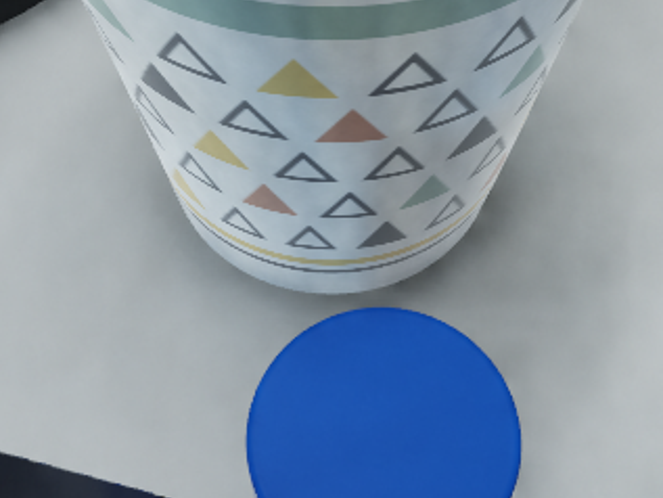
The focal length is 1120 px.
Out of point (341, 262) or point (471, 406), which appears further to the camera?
point (341, 262)

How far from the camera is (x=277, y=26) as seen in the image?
0.115 metres

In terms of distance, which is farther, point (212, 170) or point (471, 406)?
point (212, 170)

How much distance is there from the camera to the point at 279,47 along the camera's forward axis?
4.67 inches

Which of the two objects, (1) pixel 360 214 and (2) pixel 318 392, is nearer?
(2) pixel 318 392

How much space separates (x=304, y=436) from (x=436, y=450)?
1.4 centimetres

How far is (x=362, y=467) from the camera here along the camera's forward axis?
0.387ft

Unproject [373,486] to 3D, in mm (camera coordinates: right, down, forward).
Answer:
(4, 25, 117)

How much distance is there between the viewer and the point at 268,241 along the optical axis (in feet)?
0.571

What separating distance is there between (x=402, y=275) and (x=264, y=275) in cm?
2.3

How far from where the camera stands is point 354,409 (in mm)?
121

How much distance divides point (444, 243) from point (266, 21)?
0.081 metres

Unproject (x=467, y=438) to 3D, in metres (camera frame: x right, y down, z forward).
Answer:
(0.015, 0.020, 0.119)

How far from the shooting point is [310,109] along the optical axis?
0.432 ft

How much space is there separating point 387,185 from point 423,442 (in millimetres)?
45

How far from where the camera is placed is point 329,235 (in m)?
0.168

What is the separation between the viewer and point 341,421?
0.120 m
